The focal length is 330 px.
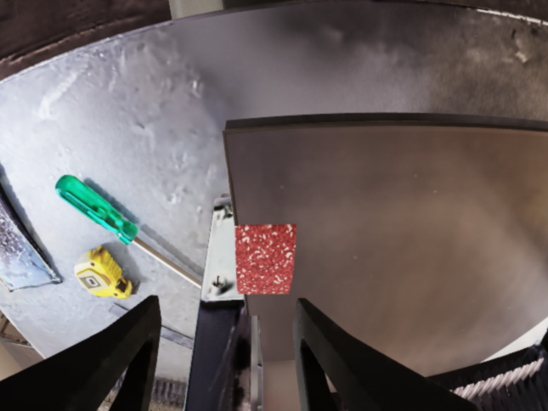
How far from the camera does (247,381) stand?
5.57 inches

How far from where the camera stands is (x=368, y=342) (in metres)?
0.197

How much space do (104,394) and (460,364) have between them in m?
0.298

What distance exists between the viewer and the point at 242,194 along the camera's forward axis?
0.421 feet

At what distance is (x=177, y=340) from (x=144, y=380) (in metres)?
0.362

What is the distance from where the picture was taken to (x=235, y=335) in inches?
6.49

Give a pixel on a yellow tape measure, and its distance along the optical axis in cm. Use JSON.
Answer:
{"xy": [93, 278], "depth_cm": 30.3}

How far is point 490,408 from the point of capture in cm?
21.4

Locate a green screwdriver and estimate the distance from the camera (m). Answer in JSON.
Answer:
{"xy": [79, 195], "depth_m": 0.255}

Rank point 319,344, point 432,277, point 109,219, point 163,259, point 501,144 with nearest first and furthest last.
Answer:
point 319,344
point 501,144
point 432,277
point 109,219
point 163,259

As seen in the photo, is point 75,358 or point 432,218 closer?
point 75,358

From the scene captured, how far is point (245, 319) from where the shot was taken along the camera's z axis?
0.174m

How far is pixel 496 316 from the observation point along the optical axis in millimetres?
200

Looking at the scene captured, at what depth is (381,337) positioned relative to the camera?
195 millimetres

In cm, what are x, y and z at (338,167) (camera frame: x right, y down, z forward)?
(2.5, -1.5, 12.4)

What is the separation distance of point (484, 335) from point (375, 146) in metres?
0.209

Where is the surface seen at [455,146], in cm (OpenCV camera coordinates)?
(7.7, -2.5, 12.2)

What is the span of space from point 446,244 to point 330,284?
0.064 metres

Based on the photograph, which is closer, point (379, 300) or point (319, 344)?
point (319, 344)
